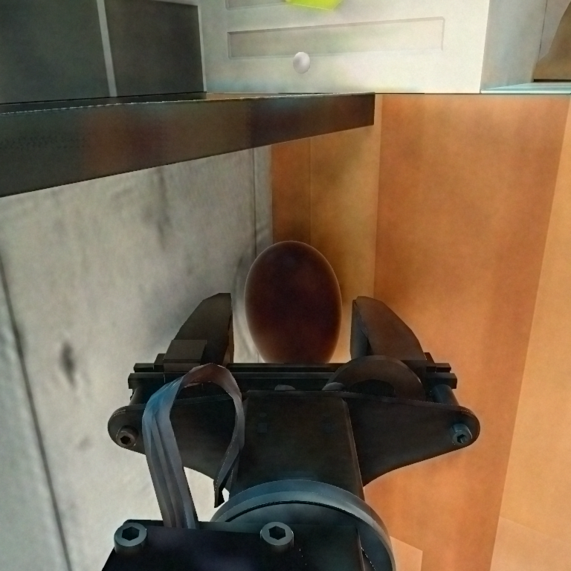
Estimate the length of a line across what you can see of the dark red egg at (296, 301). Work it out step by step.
True size ~ 3.8 cm
Edges: (243, 301), (341, 301)
Size in the image = 341 - 243 = 98 px
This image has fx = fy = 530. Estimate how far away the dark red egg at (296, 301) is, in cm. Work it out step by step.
Depth = focal length * true size / size in the image = 530 * 3.8 / 98 = 20.6 cm
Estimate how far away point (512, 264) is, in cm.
18.2
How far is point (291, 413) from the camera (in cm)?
13.6
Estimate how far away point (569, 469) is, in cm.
19.4
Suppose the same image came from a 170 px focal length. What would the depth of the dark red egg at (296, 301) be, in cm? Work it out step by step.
Depth = focal length * true size / size in the image = 170 * 3.8 / 98 = 6.6 cm
